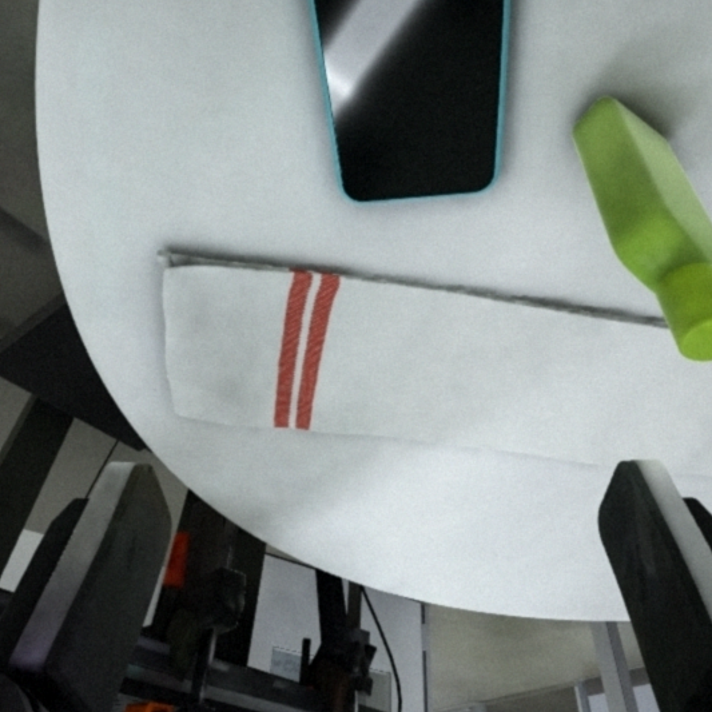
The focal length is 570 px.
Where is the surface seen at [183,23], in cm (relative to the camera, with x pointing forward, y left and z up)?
(21.9, 6.5, 12.5)

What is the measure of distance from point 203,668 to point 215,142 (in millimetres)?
417

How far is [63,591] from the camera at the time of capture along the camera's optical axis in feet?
0.270

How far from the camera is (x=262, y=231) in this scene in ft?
0.941

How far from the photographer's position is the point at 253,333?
0.334 m

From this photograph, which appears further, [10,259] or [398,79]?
[10,259]

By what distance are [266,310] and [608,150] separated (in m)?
0.189

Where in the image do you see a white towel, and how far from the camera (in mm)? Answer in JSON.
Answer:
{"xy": [535, 405], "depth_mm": 373}

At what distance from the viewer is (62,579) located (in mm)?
84

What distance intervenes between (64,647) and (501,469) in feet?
1.309

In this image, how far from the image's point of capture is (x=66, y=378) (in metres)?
1.293

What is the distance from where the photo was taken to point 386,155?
9.54 inches

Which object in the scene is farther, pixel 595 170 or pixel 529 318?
pixel 529 318

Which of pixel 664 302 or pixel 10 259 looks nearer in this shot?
pixel 664 302

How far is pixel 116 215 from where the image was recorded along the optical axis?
0.284 metres

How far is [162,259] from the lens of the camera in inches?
11.52

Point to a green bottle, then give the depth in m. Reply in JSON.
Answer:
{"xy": [620, 162], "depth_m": 0.200}

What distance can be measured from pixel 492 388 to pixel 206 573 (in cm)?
33.3

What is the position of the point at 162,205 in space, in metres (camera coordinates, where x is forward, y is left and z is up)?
(0.278, 0.093, 0.072)
